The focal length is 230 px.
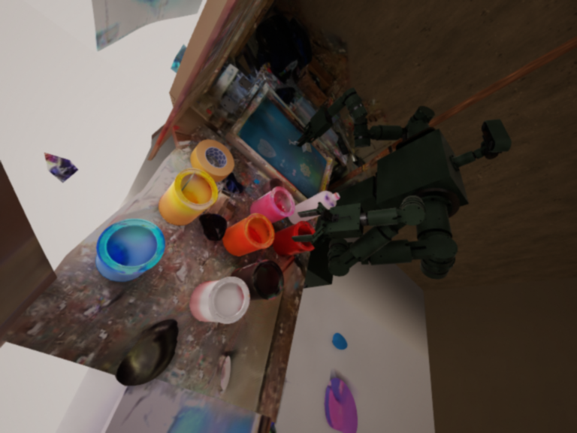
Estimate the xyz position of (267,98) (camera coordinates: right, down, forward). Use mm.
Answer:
(-108, -598, 1186)

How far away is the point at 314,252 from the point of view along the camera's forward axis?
1.517 metres

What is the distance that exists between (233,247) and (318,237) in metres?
0.275

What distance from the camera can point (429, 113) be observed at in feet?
3.878

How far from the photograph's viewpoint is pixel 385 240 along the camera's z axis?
670mm

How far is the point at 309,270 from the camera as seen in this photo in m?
1.440

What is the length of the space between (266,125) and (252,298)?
797 mm

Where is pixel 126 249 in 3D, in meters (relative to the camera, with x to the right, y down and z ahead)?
(-0.346, 0.071, 0.501)

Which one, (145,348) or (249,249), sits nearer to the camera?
(145,348)

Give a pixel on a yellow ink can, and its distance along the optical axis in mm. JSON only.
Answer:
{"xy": [196, 191], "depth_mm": 642}

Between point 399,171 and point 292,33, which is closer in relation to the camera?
point 399,171

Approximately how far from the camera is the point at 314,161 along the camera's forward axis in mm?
1290

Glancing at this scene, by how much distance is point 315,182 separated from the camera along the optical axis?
1238 mm

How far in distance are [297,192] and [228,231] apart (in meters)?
0.414

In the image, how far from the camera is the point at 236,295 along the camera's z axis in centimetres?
62.8

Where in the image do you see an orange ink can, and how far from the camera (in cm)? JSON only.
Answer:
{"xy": [247, 237], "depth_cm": 68.3}

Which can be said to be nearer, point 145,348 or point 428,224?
point 145,348

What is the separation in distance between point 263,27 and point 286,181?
2.901 ft

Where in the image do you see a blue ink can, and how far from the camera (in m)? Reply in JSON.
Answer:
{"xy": [122, 251], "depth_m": 0.495}

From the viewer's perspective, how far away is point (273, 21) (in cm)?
125.0
